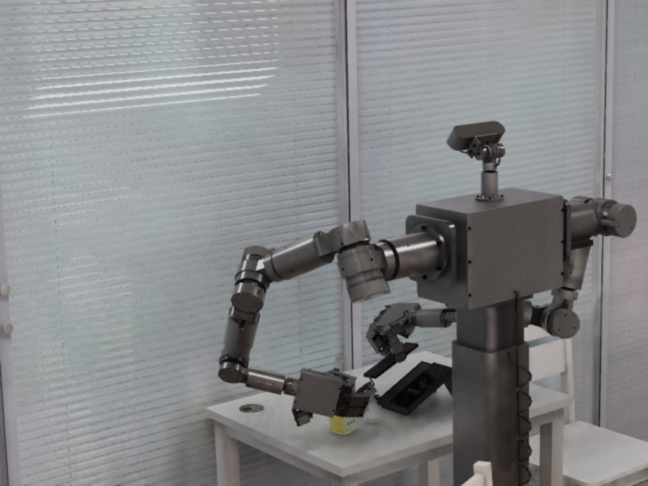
Taking depth into account, the black desk telephone at 399,401 and the telephone handset at 373,372 are 0.4 feet apart.
Depth-wise, of the black desk telephone at 399,401 and pixel 572,415, the nearer is the black desk telephone at 399,401.
The direct distance between pixel 262,249 and pixel 391,434 works out to 2.1 feet.
Of pixel 410,361 and pixel 391,434, nearest the camera position is pixel 391,434.
Measured point to point, pixel 410,361 and pixel 525,477 are 2.8 feet apart.
The distance between the lens and the telephone handset at 373,372 is 12.2 feet.
The distance of pixel 350,386 from pixel 353,199 is about 2.7 feet.
